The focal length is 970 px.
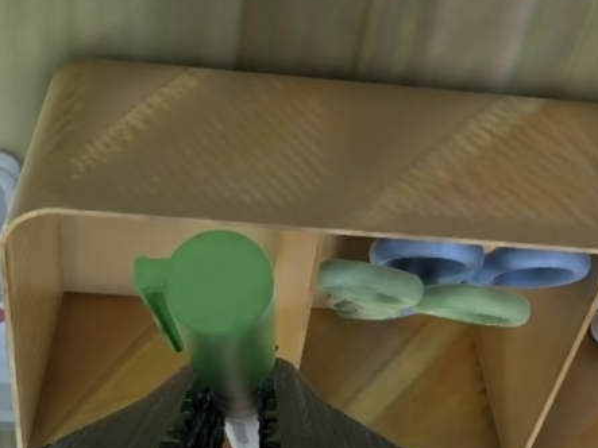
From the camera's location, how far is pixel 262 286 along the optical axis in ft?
0.345

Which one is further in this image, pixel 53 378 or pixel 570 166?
pixel 53 378

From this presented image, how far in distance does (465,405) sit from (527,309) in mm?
101

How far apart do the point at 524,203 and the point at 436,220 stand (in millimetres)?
29

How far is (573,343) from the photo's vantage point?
11.30 inches

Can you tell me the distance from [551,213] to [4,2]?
6.87 inches

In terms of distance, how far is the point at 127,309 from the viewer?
1.211ft

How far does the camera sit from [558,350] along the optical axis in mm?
298

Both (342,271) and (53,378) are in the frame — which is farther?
(53,378)

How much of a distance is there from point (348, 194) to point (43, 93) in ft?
0.378

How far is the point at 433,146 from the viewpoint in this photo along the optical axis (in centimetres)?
29.2

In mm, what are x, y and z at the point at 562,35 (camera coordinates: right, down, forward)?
(84, -60, 312)

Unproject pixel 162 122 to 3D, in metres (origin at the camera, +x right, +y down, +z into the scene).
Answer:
(-0.040, -0.030, 0.283)

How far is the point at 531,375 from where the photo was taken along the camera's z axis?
0.318m

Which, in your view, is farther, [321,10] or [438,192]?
[321,10]

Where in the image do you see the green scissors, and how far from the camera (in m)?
(400, 286), 0.258 m

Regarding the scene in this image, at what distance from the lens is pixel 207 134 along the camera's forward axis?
281 mm

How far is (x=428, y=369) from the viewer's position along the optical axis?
366 mm
